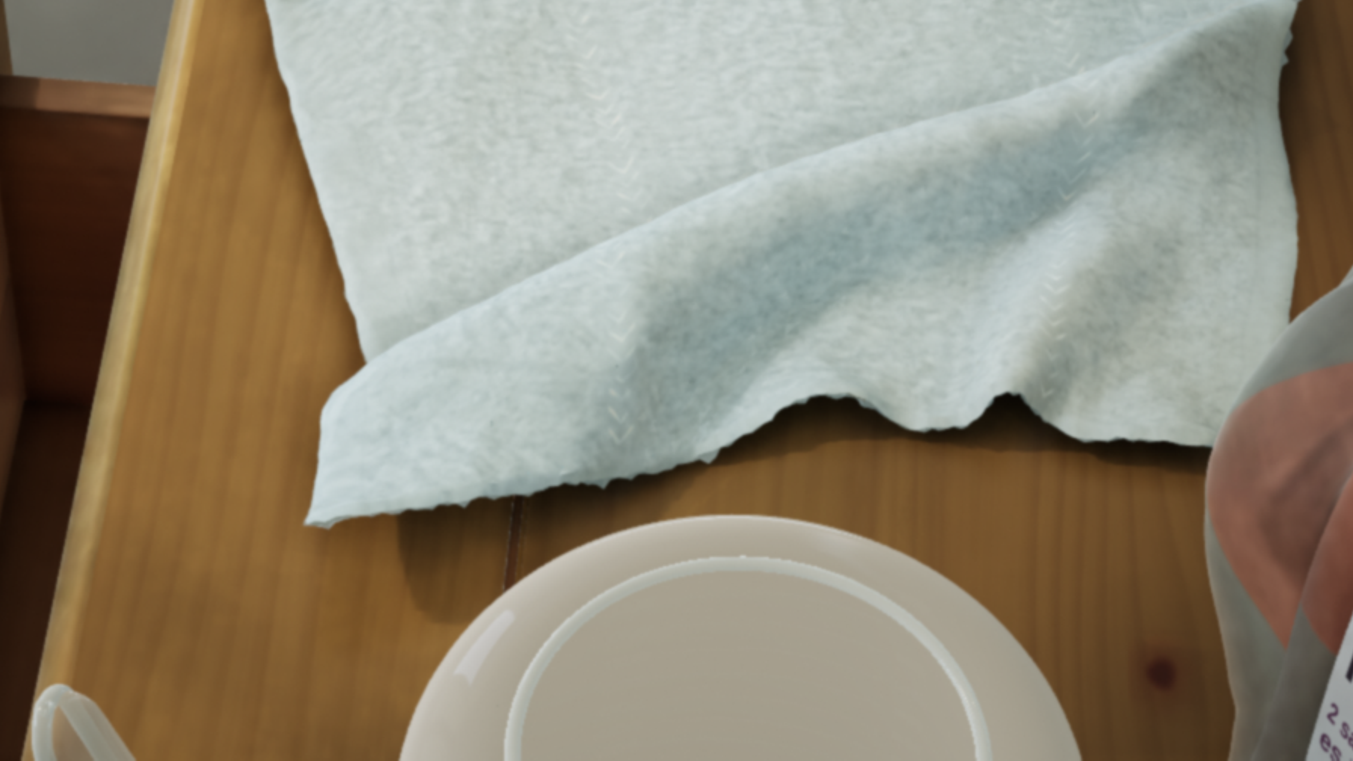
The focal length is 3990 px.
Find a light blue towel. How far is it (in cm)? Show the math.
Position in the image: (665, 91)
Endpoints: (308, 167), (1286, 58)
Apparent size = sqrt((1286 - 308)**2 + (167 - 58)**2) = 984 px
Physical size ~ 20.8 cm
Depth = focal length * physical size / apparent size = 3990 * 20.8 / 984 = 84.3 cm
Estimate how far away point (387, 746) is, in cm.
74.1
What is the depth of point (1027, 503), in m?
0.78
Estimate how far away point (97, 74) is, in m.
2.01
